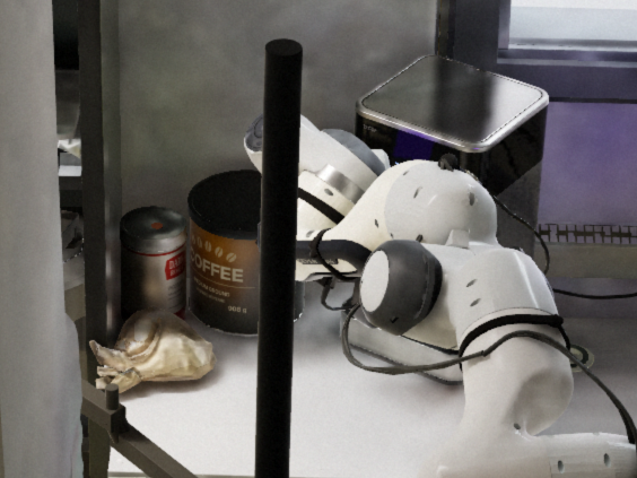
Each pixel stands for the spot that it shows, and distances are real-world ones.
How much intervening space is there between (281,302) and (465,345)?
41.6 centimetres

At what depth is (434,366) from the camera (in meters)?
2.97

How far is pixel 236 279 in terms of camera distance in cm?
381.9

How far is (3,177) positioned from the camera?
210.3 centimetres

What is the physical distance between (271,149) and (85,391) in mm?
524

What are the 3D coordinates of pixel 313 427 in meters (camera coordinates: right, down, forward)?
(-0.007, 0.243, 3.684)

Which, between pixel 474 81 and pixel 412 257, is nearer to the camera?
pixel 412 257

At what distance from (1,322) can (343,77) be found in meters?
1.83

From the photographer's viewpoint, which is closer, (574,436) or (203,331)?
(574,436)

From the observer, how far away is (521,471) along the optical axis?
2.81m

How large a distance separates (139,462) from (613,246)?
4.405 ft

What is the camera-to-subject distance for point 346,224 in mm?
3279

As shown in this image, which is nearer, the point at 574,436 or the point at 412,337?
the point at 574,436

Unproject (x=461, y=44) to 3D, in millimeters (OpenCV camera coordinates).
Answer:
(199, -270, 3966)

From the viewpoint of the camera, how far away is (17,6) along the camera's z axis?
217.6 centimetres

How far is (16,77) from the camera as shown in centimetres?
217.4

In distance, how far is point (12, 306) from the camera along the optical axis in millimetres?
2169
